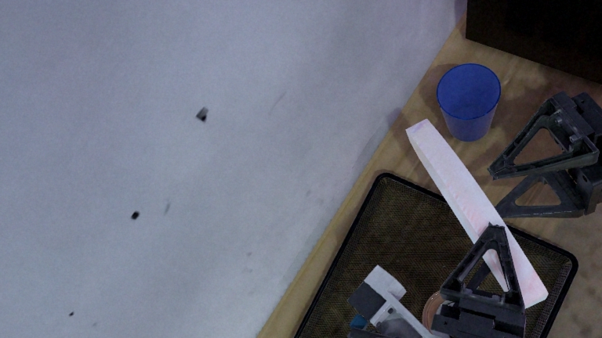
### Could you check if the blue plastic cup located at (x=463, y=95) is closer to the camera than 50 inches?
Yep.

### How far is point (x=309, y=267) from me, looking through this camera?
28.0 inches.

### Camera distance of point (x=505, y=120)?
26.7 inches.

